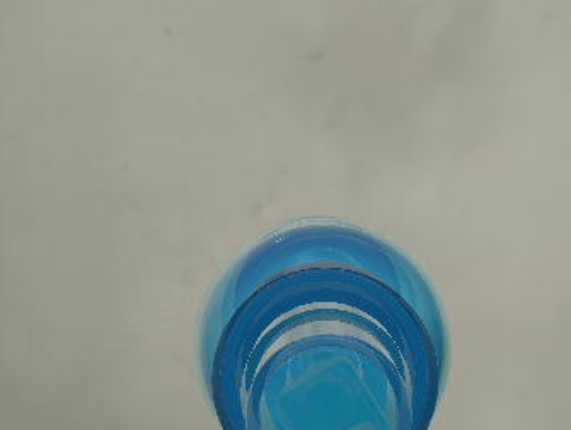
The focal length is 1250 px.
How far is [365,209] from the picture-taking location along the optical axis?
0.225 metres

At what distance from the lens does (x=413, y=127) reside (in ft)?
0.737

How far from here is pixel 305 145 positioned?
225 mm

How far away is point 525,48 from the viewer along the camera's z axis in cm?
22.4

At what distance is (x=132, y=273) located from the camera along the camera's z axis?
226 millimetres

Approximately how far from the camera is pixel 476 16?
0.224 meters

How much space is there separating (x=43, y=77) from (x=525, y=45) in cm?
8.6

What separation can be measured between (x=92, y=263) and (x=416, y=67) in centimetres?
6.8

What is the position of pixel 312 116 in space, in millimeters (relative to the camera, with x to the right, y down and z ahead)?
(5, -18, 225)

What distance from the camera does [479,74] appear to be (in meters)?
0.224

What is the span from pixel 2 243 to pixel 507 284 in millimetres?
91

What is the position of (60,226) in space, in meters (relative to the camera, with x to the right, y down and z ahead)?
(-0.040, 0.002, 0.226)

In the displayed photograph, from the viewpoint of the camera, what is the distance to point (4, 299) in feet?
0.742

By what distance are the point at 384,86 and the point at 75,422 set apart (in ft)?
0.269

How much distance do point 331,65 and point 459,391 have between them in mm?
63

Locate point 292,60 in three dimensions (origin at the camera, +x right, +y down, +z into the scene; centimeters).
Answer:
(0.1, -2.8, 22.5)

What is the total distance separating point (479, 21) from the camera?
0.736ft
